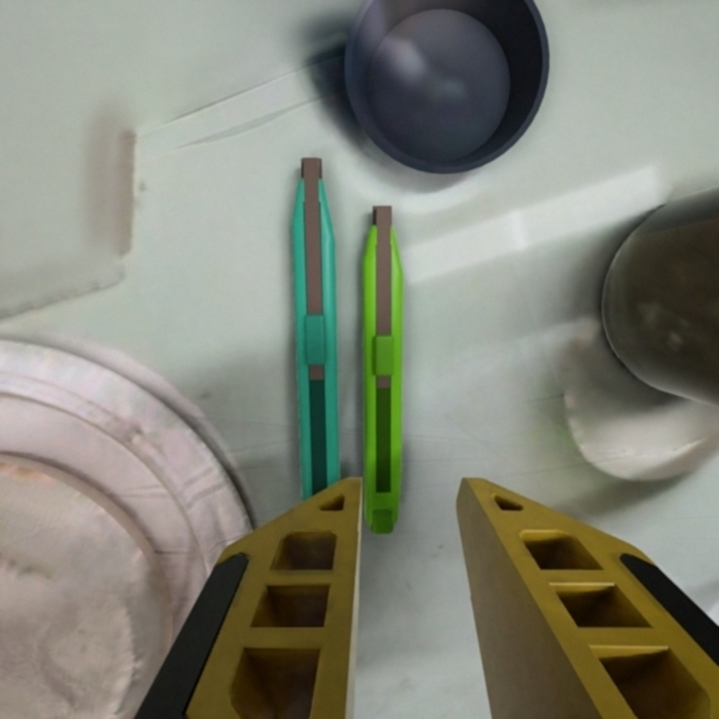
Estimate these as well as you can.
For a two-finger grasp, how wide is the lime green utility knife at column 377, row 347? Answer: ~1.3 centimetres
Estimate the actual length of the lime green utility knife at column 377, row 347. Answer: ~11.0 centimetres
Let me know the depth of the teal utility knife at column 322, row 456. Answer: ~12.9 centimetres
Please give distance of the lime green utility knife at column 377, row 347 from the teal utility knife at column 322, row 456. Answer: ~4.2 centimetres
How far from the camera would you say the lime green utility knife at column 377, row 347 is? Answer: ~12.1 centimetres
